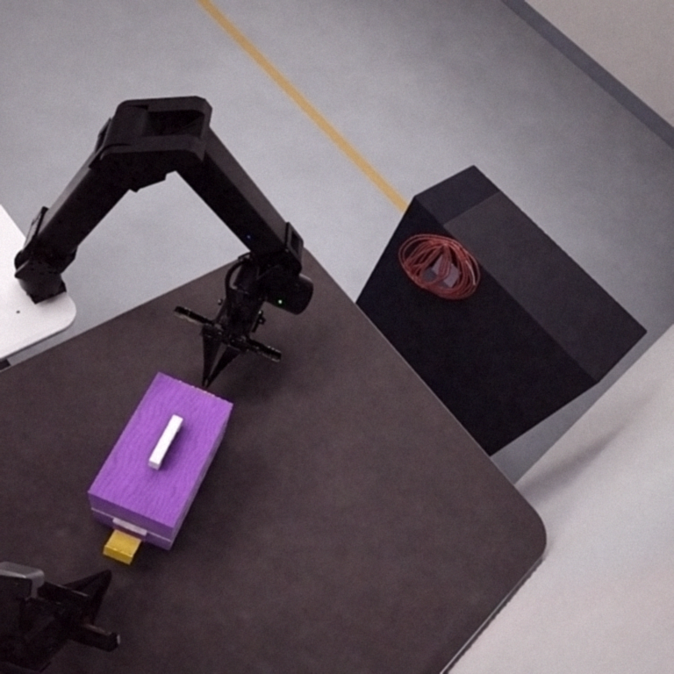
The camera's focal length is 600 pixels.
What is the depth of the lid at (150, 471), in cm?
74.6
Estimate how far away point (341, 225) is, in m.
2.233
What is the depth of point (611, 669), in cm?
54.1
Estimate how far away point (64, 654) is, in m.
0.726
